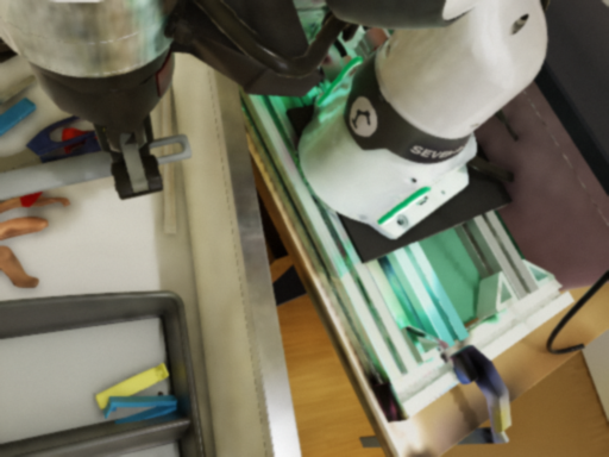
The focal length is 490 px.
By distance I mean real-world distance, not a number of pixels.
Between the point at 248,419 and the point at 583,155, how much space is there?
1.411 ft

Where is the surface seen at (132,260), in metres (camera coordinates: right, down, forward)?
(-0.171, 0.031, 0.487)

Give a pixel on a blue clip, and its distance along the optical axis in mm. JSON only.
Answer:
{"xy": [170, 404], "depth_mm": 429}

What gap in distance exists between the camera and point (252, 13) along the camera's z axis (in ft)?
0.79

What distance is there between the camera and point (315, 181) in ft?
1.67

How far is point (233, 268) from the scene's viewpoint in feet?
1.26

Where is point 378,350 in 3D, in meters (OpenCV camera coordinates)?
(0.072, 0.118, 0.476)

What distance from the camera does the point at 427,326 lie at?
51.9 centimetres

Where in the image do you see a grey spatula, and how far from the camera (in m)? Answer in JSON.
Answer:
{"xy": [48, 173], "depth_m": 0.370}

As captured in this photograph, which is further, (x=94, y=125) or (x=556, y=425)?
(x=556, y=425)

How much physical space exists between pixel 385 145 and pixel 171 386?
289mm

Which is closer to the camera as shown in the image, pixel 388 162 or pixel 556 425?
pixel 388 162

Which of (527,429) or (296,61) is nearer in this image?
(296,61)

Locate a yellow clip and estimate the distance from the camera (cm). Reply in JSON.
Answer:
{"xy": [117, 390], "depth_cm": 42.2}

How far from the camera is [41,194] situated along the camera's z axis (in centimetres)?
47.7

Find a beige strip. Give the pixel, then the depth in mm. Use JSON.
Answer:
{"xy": [167, 179], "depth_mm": 530}

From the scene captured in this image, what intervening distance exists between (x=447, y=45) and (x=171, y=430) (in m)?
0.37

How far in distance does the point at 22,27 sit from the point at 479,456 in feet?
4.88

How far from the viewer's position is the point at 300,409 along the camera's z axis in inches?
47.68

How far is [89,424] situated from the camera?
413 mm

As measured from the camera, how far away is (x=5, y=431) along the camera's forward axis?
390 millimetres
